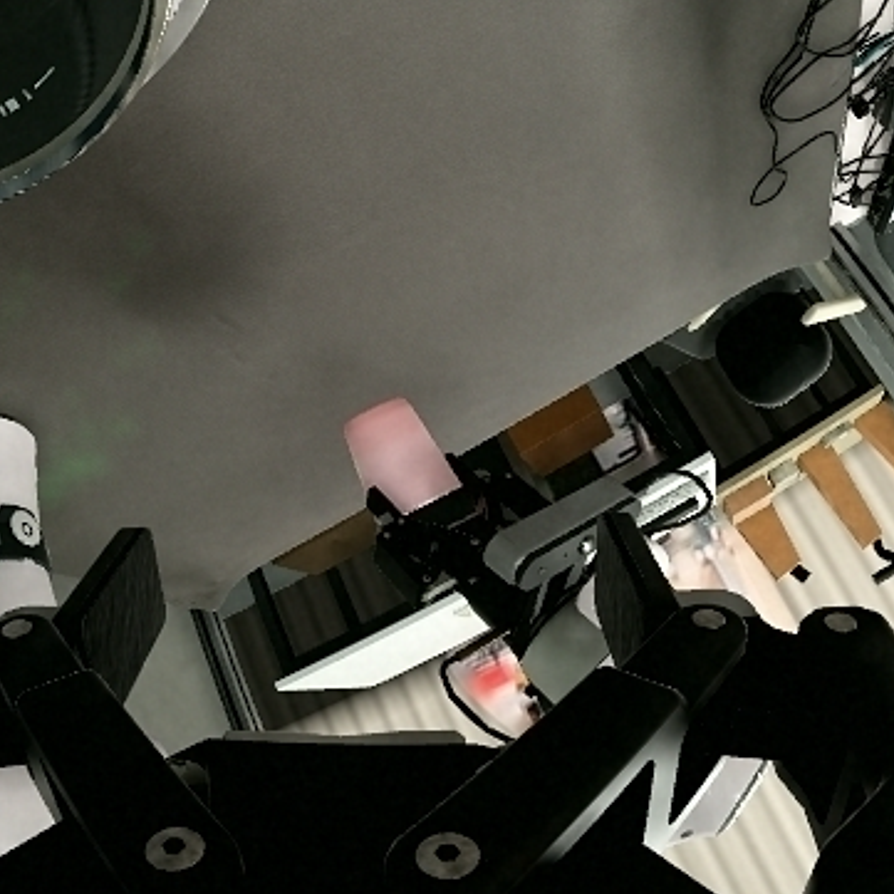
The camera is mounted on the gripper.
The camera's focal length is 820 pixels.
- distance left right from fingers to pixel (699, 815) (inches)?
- Right 6.7in.
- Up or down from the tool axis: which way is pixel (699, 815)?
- Down.
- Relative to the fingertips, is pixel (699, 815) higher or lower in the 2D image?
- Lower.
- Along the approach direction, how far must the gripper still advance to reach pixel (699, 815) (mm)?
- 200mm.
